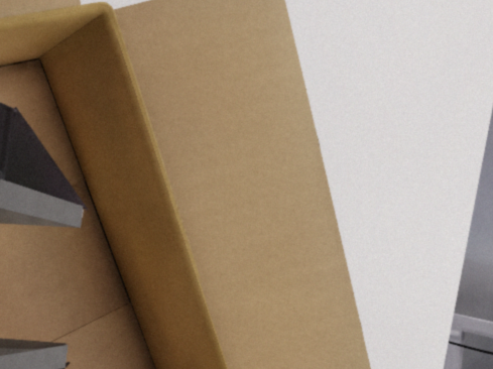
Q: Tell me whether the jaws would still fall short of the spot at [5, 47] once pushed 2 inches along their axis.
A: yes
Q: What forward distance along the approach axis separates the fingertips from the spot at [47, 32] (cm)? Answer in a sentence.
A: Moving straight along its axis, the tool tip reaches the level of the spot at [47, 32] after 6.6 centimetres.
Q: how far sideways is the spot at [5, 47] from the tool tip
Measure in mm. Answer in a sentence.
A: I need to move sideways to line up with the spot at [5, 47], and the move is 60 millimetres to the left.
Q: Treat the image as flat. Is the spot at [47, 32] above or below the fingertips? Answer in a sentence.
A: In the image, the spot at [47, 32] is above the fingertips.
